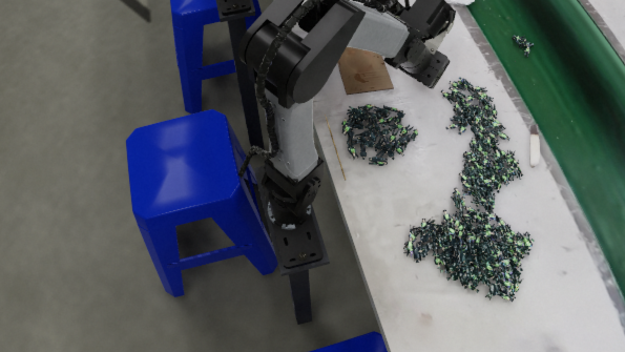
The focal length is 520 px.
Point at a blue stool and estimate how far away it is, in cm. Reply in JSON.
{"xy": [182, 171], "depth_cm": 124.7}
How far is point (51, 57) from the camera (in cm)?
198.7
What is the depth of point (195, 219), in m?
1.24
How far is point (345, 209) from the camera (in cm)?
91.5
